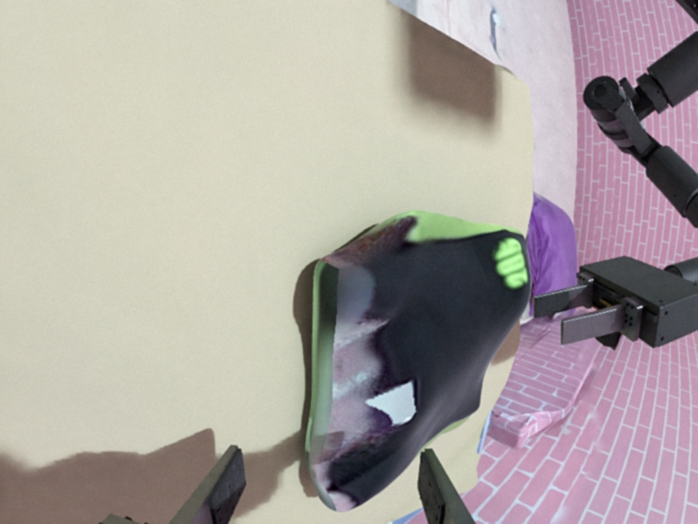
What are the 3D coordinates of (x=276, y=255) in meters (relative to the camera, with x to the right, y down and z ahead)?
(-0.042, -0.004, 0.199)

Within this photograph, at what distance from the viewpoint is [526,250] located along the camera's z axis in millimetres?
309

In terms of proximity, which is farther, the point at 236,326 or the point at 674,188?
the point at 674,188

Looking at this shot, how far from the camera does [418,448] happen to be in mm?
270

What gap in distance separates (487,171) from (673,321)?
9.63 inches

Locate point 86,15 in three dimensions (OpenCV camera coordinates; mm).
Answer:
(-125, -117, 102)

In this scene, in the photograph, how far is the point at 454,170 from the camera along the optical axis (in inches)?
11.42

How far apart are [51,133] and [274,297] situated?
15.2 cm

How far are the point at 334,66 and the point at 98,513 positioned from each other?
329mm

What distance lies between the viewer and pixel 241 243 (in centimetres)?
18.3

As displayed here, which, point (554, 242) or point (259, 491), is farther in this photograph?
point (554, 242)

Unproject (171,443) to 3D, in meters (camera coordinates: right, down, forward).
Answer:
(-0.108, 0.110, 0.173)

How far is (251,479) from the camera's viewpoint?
0.706 feet

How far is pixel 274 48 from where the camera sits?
0.554 ft

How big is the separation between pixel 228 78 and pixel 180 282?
0.110 metres

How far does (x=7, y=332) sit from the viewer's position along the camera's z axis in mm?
108

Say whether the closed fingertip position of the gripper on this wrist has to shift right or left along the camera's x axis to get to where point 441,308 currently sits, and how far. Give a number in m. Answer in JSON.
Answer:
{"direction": "right", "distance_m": 0.073}

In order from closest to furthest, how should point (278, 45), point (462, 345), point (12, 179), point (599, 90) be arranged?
point (12, 179)
point (278, 45)
point (462, 345)
point (599, 90)

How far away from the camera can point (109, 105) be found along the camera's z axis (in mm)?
124

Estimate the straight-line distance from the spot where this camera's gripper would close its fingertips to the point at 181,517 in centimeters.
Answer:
7.9

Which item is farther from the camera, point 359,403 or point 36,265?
point 359,403

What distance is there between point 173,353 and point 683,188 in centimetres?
59.3

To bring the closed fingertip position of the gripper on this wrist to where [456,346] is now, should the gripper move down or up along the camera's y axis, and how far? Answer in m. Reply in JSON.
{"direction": "up", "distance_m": 0.040}

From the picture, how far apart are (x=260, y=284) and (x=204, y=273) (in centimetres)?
3.4

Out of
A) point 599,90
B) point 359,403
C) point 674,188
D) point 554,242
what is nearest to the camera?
point 359,403

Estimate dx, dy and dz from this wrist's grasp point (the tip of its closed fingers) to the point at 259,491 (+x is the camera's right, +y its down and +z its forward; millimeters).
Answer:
(-60, 73, 72)

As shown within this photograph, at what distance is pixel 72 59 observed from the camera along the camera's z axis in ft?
0.346
